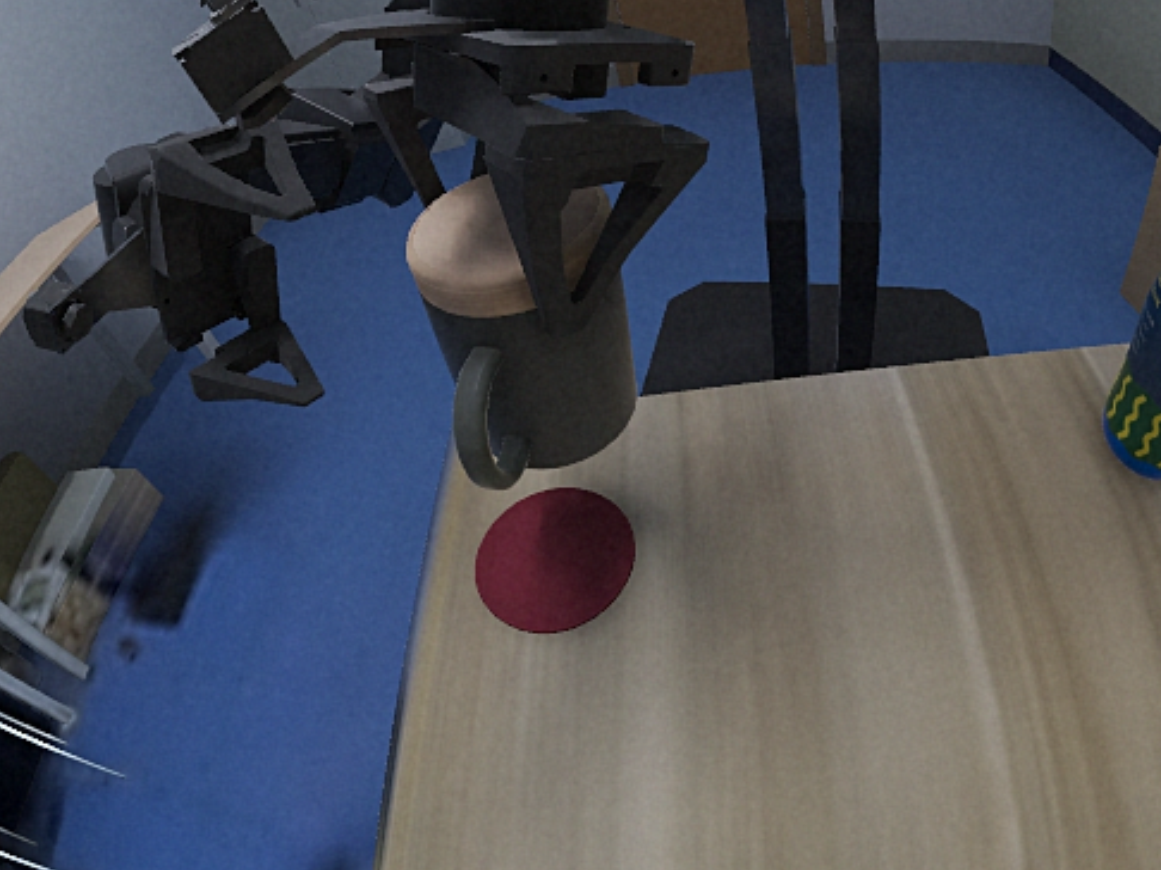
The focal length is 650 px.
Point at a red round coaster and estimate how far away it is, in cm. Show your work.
Position in the image: (555, 584)
Edge pixels: (497, 618), (613, 502)
Apparent size = √((613 − 497)² + (618 − 502)²) = 164 px
Physical size ≈ 9.3 cm
Distance from the camera = focal length × physical size / apparent size = 650 × 9.3 / 164 = 36.9 cm
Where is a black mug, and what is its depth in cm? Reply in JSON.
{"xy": [476, 331], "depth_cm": 22.1}
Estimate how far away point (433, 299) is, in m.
0.22
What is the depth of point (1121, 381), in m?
0.29
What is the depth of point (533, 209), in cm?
16.2
